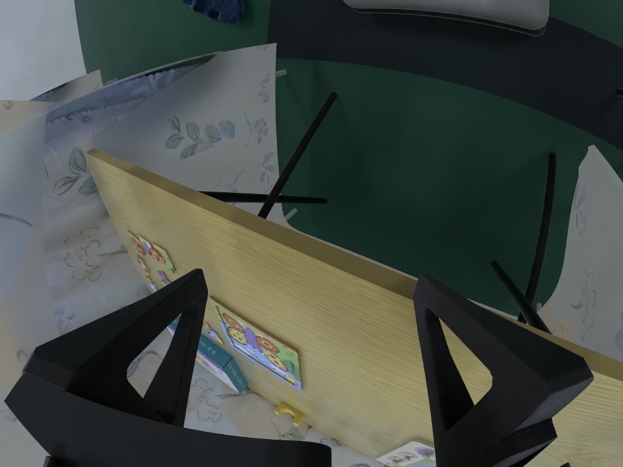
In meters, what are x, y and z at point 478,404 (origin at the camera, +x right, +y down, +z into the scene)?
(0.047, 0.048, 0.063)

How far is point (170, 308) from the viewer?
0.279 ft

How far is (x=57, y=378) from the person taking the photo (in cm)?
3.9

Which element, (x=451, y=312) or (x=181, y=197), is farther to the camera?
(x=181, y=197)

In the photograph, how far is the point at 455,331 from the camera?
8.2 centimetres

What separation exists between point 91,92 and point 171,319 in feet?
3.107

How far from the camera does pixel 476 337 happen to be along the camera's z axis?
0.228 feet

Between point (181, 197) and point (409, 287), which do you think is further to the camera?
point (181, 197)

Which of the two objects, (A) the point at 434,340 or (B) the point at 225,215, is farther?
(B) the point at 225,215

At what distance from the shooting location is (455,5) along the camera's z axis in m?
0.414

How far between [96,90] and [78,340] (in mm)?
965

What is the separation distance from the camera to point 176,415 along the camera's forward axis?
0.083 metres

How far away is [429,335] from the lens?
0.101 metres

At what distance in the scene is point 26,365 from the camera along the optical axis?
0.126 ft

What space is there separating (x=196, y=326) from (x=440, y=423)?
0.326ft

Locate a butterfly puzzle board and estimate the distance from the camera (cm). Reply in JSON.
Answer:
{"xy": [288, 359], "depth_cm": 36.0}

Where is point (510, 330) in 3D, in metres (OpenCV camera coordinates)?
(0.053, 0.026, 0.063)

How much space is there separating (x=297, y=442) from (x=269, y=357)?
39.9 centimetres
